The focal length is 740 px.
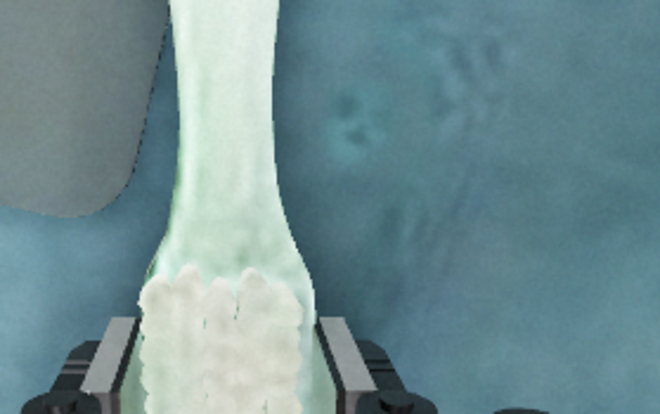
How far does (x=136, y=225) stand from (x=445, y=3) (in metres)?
0.082

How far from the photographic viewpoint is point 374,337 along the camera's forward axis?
0.176 metres

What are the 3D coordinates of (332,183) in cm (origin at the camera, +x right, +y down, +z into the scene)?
(0.0, -0.5, 16.7)

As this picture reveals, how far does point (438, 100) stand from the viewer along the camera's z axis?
0.545ft

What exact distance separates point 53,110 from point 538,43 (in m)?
0.105

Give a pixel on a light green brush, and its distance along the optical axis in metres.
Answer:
(214, 391), 0.136 metres

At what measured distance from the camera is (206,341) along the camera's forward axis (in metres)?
0.138

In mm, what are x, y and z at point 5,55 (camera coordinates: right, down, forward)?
(-69, -32, 148)

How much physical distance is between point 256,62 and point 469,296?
0.253 ft

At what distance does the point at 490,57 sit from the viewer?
0.166 meters

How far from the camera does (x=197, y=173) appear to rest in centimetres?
13.8

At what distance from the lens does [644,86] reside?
0.564ft

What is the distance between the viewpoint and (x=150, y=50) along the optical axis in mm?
152

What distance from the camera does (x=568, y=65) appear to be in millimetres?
169
